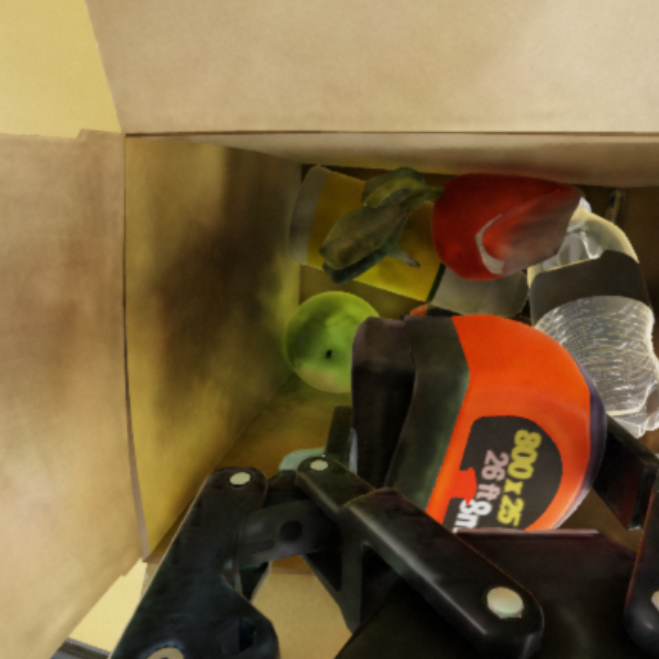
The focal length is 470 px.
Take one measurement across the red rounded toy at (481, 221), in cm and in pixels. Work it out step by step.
Real span ≈ 13.8 cm
Endpoints: (332, 227), (570, 219)
Span in pixels = √((570 − 332)² + (227 − 219)²) = 238 px
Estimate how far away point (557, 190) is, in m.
0.24
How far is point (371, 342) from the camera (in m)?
0.14
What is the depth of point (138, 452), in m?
0.18
